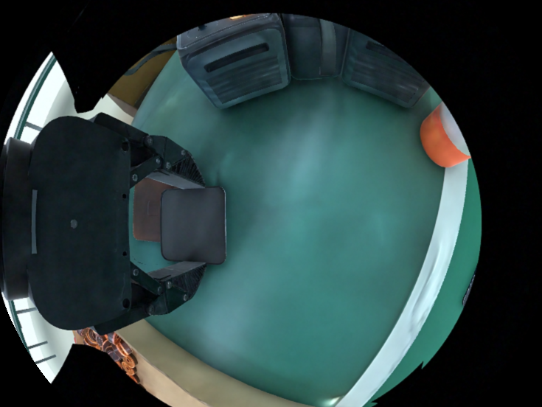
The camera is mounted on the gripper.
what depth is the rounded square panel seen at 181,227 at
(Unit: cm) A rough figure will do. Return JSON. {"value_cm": 18}
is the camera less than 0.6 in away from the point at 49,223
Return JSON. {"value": false}
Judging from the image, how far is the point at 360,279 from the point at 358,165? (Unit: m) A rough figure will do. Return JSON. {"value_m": 0.10}
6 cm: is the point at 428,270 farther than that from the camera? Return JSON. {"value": true}
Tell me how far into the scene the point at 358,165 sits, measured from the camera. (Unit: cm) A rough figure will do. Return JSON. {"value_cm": 17}
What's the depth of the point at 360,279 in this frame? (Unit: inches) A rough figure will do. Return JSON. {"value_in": 6}
